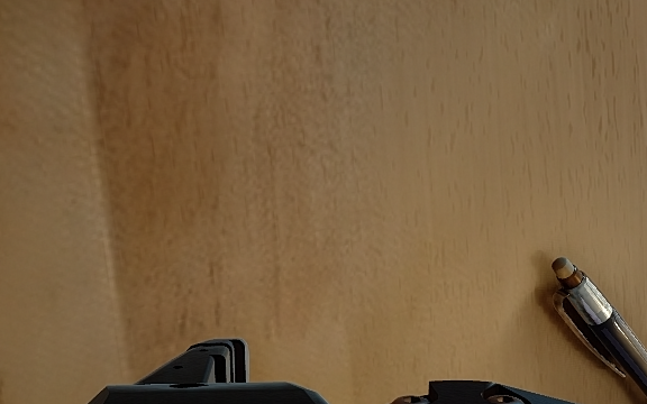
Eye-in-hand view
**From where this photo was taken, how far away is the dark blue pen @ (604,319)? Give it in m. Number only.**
0.277

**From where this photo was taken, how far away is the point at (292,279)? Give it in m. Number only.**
0.226

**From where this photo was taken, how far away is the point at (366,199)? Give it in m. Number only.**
0.236

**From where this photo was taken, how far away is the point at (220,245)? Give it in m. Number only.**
0.214

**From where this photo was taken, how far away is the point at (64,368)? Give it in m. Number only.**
0.196

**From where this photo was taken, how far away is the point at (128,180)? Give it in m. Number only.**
0.200

